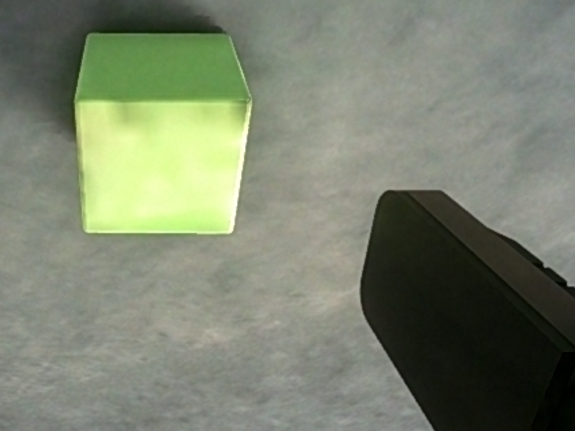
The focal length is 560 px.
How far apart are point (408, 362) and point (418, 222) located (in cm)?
1.9

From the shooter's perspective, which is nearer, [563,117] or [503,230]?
[563,117]

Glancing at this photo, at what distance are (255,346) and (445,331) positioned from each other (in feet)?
0.49

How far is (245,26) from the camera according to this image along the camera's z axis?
137 mm

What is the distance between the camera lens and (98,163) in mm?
112

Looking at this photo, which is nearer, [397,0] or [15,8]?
[15,8]

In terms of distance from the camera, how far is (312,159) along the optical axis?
0.547 ft

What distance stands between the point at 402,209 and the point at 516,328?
0.081ft

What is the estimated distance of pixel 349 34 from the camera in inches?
5.71

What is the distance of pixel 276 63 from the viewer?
14.5cm

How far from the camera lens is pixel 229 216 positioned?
0.13m

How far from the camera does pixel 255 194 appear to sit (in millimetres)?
170

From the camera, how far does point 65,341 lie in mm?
195

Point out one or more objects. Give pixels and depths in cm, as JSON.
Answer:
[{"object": "green cube", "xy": [145, 87], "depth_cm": 10.8}]

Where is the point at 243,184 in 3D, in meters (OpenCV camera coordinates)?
(-0.014, -0.009, 0.167)

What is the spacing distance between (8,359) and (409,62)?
0.17m

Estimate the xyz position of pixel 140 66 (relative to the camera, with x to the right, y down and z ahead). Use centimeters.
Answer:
(-3.2, -3.2, 11.6)
